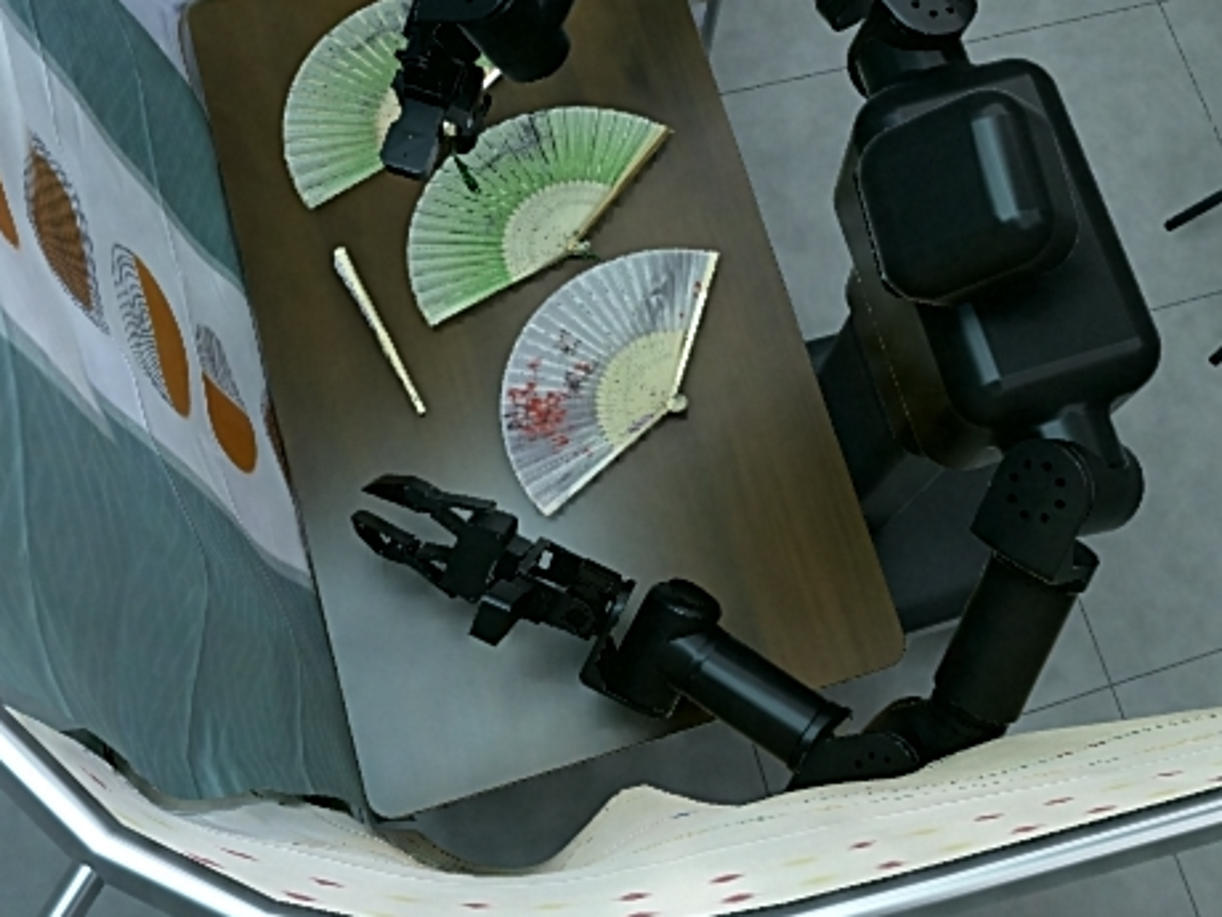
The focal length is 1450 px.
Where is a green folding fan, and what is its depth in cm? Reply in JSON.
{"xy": [567, 190], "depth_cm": 170.9}
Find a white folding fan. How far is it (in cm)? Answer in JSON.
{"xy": [569, 415], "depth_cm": 162.6}
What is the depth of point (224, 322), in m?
1.498
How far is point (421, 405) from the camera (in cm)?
160.2
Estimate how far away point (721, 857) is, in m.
0.726
